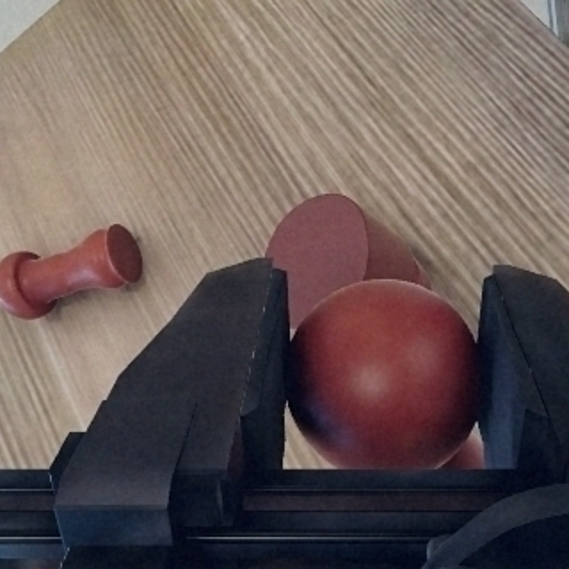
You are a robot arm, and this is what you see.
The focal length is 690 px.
Q1. What is the distance between the camera and the red knobbed rod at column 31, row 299 in m? A rough figure will do. Digits only.
A1. 0.28

Q2. left shift needed to align gripper with the red knobbed rod? True or false?
A2. true

